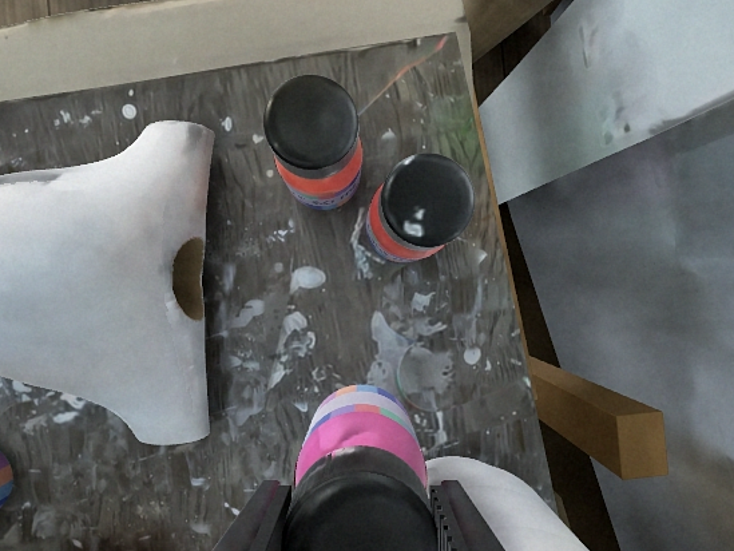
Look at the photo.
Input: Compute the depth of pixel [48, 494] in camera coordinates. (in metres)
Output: 0.240 metres
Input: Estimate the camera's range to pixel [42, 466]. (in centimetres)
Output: 24.0 centimetres
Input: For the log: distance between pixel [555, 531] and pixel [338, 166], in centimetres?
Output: 15.9 centimetres
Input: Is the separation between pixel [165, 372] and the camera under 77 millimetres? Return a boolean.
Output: false
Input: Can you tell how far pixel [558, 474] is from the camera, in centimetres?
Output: 100.1 centimetres
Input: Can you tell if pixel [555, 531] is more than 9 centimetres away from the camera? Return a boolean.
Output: true
